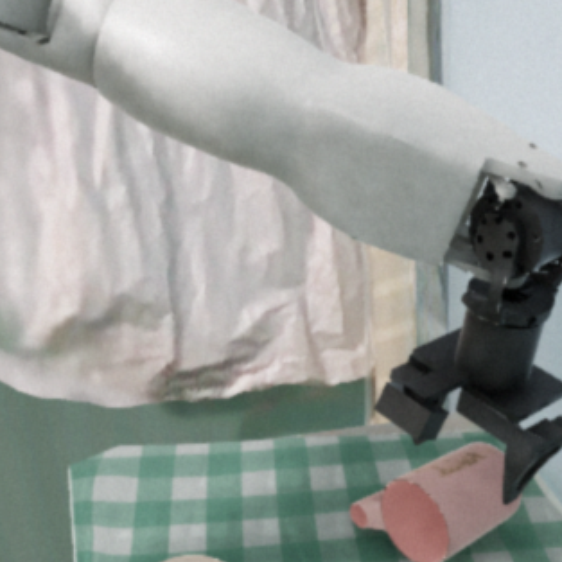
Prompt: Is the point at (494, 519) less than 40 cm away from where the picture was taken?
Response: no

Prompt: Is the point at (512, 363) less than 50 cm away from where the picture was taken?
Response: no

Prompt: Is the pink cup at (464, 507) less than 100 cm away from where the picture was taken?
Response: yes

